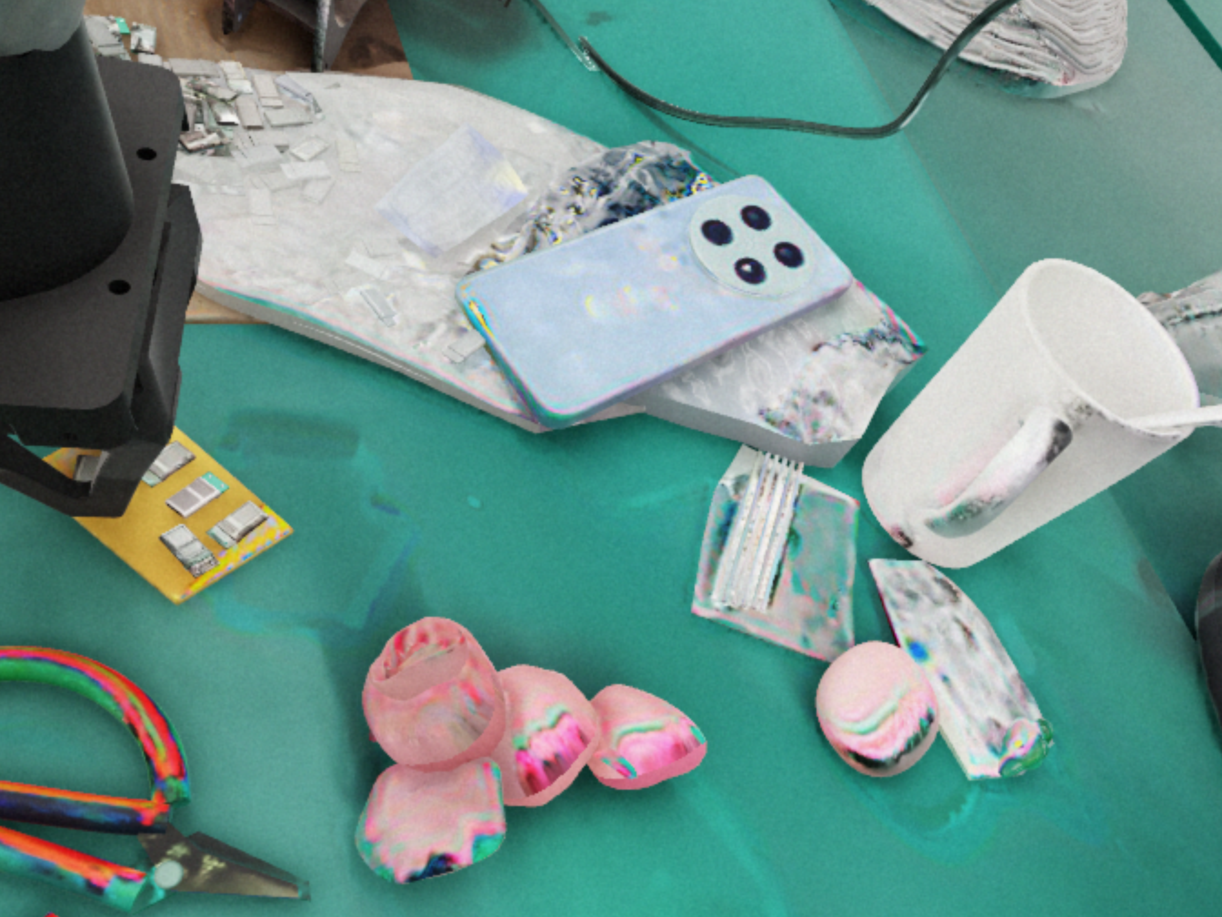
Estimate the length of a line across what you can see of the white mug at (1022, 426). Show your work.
Real span ≈ 7.6 cm
Edge pixels: (952, 356), (1092, 496)
Apparent span = √((1092 - 952)² + (496 - 356)²) = 198 px
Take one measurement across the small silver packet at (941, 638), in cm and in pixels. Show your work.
Real span ≈ 8.6 cm
Edge pixels: (895, 560), (1001, 740)
Apparent span = √((1001 - 895)² + (740 - 560)²) = 209 px
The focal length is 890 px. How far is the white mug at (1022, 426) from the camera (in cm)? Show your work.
Distance from the camera = focal length · real span / apparent span = 890 · 7.6 / 198 = 34.2 cm
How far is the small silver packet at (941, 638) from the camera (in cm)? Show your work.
Distance from the camera = focal length · real span / apparent span = 890 · 8.6 / 209 = 36.6 cm
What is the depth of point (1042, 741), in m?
0.347
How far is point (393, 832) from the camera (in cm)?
24.0
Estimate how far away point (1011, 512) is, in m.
0.353
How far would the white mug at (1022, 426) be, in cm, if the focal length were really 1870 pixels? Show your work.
Distance from the camera = focal length · real span / apparent span = 1870 · 7.6 / 198 = 71.8 cm
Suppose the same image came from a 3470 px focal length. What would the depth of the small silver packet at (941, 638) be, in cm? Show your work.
Distance from the camera = focal length · real span / apparent span = 3470 · 8.6 / 209 = 142.8 cm
